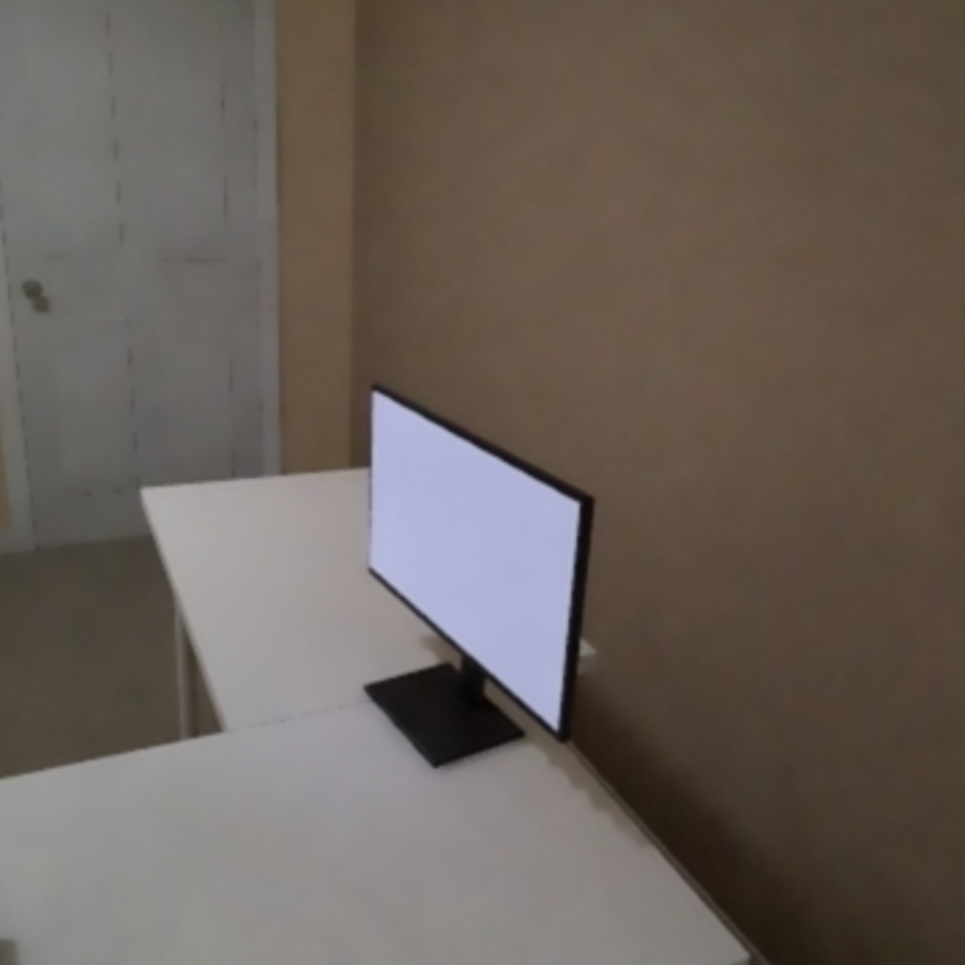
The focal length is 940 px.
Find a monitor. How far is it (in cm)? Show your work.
Position in the image: (479, 553)
Edge pixels: (473, 754), (484, 440)
Apparent span = √((484 - 473)² + (754 - 440)²) = 314 px
Physical span ≈ 44.0 cm
Depth = focal length · physical span / apparent span = 940 · 44.0 / 314 = 131.7 cm
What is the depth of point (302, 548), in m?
1.88
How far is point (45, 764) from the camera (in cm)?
232.8
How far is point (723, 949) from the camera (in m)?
1.00
